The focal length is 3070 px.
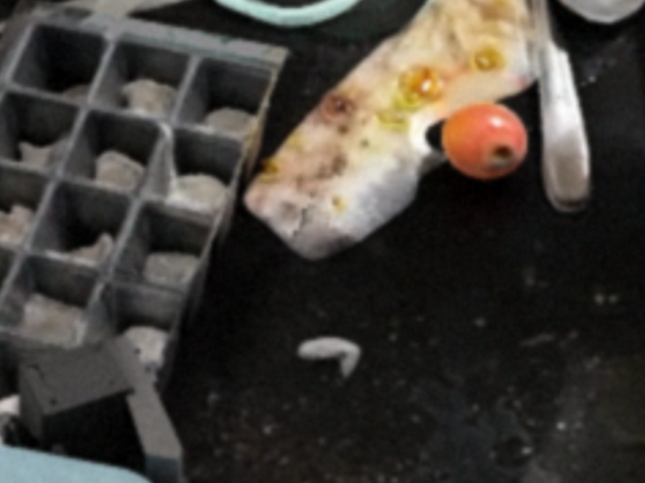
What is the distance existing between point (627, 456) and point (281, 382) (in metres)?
0.106

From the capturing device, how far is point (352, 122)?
97.6 centimetres

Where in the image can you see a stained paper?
[481, 6]

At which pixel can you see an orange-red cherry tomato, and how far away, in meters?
[467, 135], 0.947 meters

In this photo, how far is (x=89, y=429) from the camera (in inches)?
29.64

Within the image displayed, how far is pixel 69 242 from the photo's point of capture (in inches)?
36.96

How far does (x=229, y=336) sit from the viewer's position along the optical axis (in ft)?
3.076

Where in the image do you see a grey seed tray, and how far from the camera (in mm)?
(226, 72), 950 mm

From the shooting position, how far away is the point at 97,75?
0.945 meters

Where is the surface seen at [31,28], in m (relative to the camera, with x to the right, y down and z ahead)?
(-0.090, -0.066, 0.956)

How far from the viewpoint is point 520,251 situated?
0.951 m

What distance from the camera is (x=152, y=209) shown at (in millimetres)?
921

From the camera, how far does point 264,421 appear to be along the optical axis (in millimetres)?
921

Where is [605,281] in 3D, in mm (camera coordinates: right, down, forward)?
(87, 12, 944)
